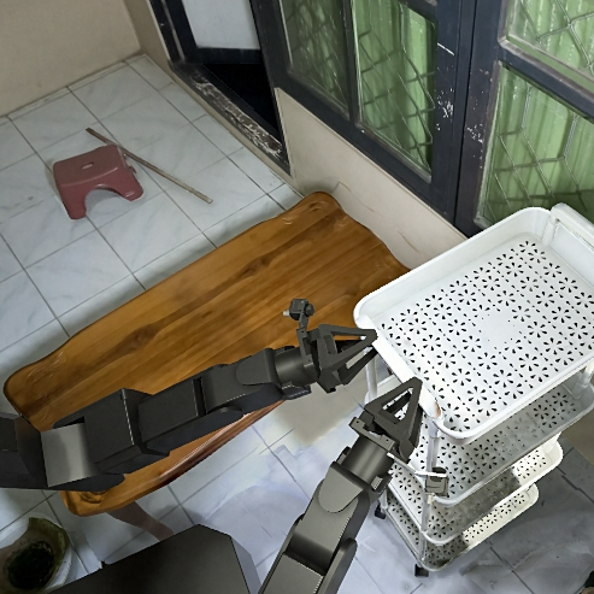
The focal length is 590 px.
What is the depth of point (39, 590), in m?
1.633
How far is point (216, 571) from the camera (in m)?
1.388
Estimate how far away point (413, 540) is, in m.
1.598
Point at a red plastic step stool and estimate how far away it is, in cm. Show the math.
Location: (115, 171)
Edge pixels: (59, 193), (133, 168)
Size in pixels = sqrt((133 - 59)**2 + (193 - 168)**2) = 78 px
True size ~ 31.8 cm
Distance = focal length * true size / size in pixels = 590 * 31.8 / 78 = 240.5 cm
